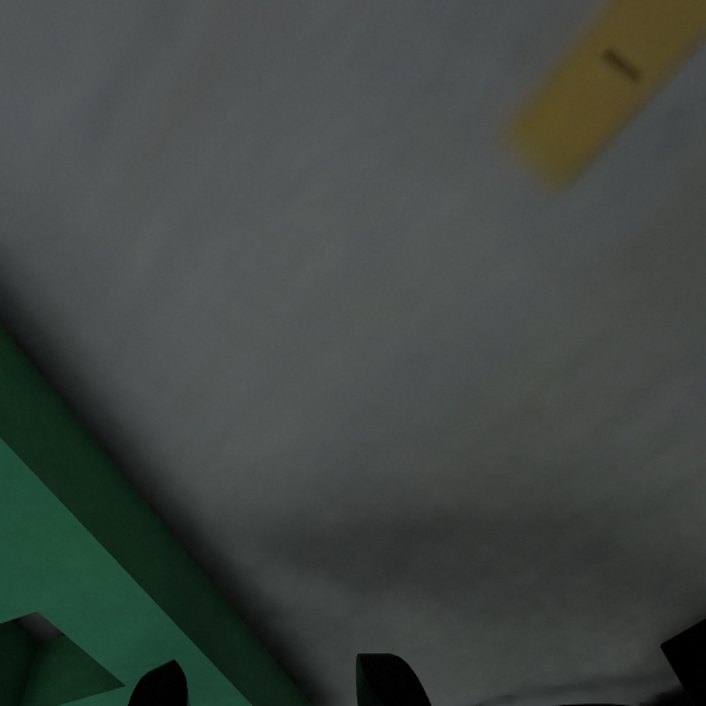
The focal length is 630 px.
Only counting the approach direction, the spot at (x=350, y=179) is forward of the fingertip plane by 36 millimetres.
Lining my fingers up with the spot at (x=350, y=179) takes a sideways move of 11 millimetres right.
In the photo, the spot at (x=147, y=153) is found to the left of the gripper.
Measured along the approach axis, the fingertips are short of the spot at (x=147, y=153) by 35 millimetres.
